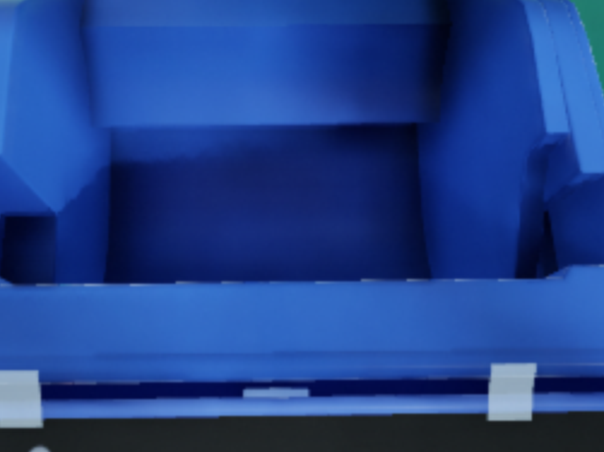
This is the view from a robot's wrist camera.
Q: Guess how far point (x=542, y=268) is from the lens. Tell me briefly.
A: Looks like 10.6 centimeters.
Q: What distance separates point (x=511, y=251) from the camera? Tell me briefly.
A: About 10.8 centimeters from the camera.
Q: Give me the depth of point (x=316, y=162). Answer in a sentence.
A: It's roughly 14.7 centimeters from the lens.
